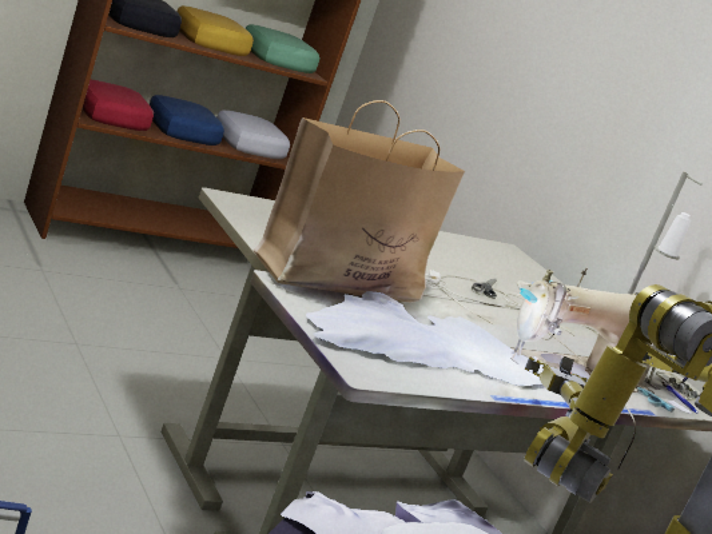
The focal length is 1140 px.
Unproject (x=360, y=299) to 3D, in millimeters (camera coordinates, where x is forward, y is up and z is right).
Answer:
(2869, -82, 10)

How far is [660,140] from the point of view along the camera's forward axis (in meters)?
3.665

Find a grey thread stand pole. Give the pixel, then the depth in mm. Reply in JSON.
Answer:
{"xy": [675, 194], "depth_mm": 3295}

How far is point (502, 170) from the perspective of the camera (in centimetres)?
433.7

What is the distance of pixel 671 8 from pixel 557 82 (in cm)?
54.9

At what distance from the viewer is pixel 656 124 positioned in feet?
12.105

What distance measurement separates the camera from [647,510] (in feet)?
11.512

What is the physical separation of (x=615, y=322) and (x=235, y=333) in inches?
41.90

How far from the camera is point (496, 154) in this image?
438.5 cm

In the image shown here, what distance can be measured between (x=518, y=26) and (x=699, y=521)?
2.490 m

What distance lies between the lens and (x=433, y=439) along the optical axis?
10.049ft

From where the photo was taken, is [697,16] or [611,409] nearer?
[611,409]

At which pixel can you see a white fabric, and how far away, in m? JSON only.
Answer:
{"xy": [472, 351], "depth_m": 2.846}

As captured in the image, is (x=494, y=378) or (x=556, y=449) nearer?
(x=556, y=449)

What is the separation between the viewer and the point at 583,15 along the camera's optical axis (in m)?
4.065

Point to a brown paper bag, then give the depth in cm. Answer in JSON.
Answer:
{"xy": [330, 212], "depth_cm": 277.3}

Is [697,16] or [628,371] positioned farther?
[697,16]

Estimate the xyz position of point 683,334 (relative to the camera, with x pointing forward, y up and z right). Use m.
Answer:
(1.949, -0.115, 0.560)

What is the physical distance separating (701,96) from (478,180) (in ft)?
3.641

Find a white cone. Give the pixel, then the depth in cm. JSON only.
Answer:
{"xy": [671, 244], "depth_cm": 326.7}

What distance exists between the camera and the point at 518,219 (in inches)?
166.06
